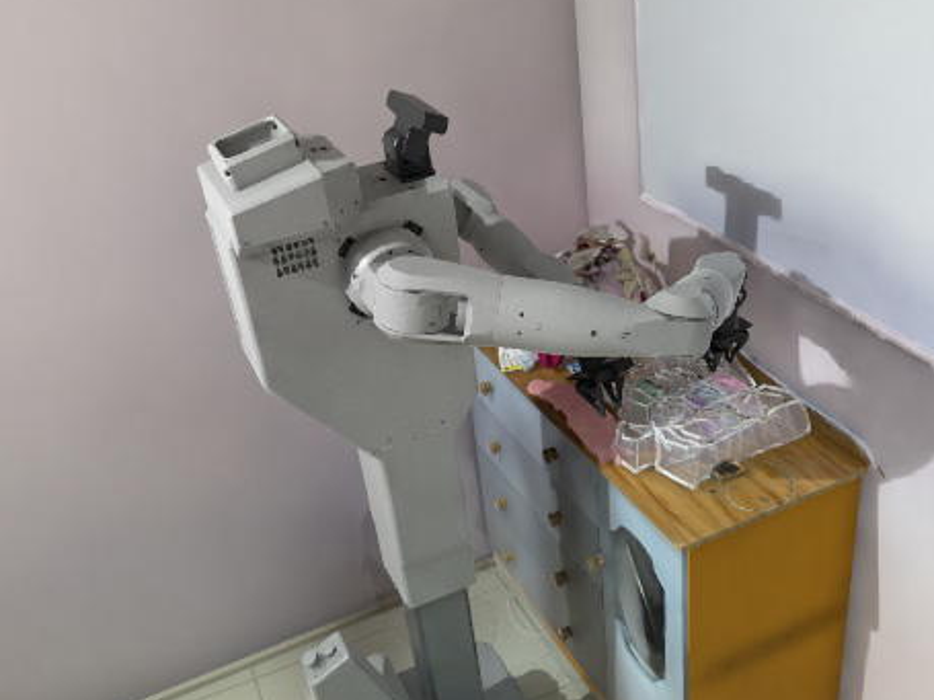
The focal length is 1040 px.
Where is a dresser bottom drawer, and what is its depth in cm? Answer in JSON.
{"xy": [536, 584], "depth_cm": 291.5}
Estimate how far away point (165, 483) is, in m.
2.723
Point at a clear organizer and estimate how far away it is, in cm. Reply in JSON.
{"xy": [707, 446], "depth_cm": 207.5}
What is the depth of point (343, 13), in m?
2.378
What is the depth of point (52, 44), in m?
2.153
